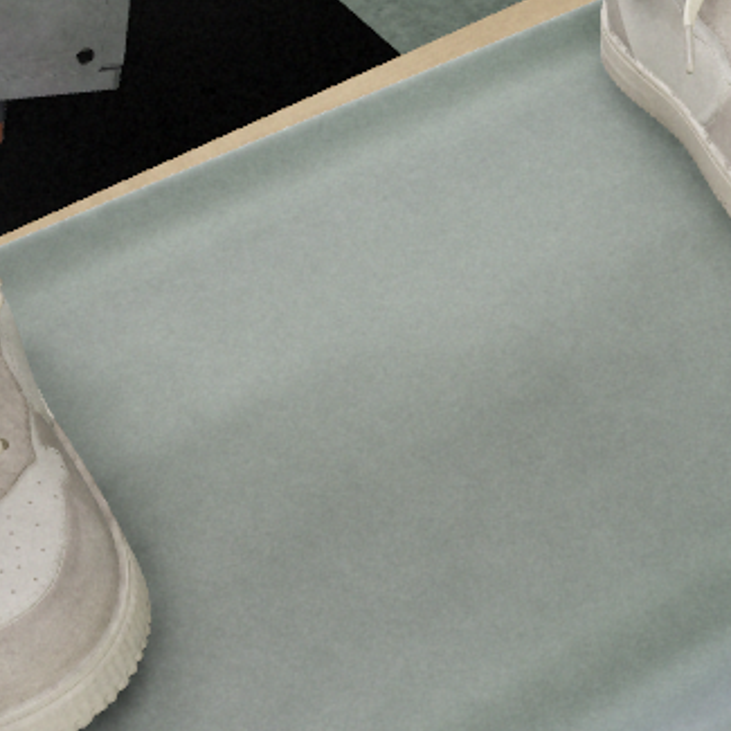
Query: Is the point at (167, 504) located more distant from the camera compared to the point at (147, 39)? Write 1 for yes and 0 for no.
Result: 0
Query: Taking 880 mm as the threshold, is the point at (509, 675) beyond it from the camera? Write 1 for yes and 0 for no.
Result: 0
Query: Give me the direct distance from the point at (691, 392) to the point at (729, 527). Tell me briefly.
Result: Straight line: 47 mm.
